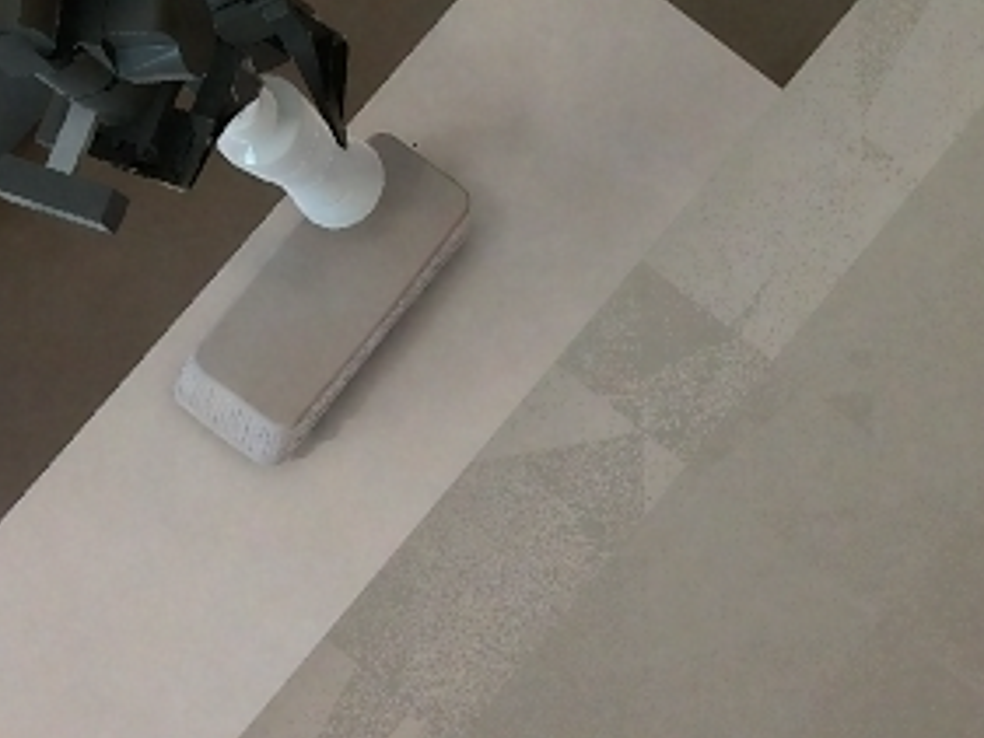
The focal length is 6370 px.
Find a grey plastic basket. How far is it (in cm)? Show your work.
Location: (281, 372)
Opposite edges: (216, 433), (433, 164)
Apparent span = sqrt((433 - 216)^2 + (433 - 164)^2) = 346 px
Physical span ≈ 24.7 cm
Depth = focal length * physical span / apparent span = 6370 * 24.7 / 346 = 454.7 cm
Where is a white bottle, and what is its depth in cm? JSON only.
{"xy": [358, 173], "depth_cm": 443.1}
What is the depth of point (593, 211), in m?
4.590
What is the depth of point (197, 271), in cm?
535.4
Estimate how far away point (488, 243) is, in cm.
457.1
